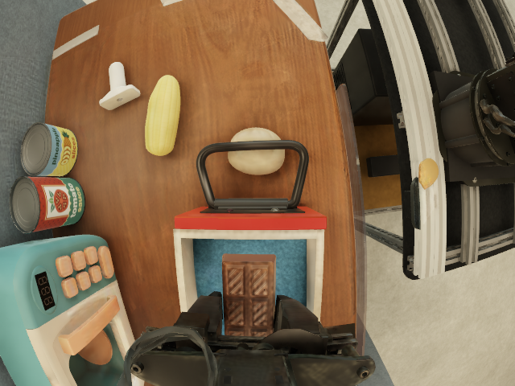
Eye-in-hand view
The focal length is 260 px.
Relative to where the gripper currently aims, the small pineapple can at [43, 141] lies 24.1 cm to the left and 12.6 cm up.
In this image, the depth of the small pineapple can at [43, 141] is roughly 22.3 cm.
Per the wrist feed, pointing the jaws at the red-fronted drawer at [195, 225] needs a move up.
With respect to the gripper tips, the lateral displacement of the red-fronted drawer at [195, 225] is 4.0 cm to the left.
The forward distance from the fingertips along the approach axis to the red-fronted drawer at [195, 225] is 3.8 cm.
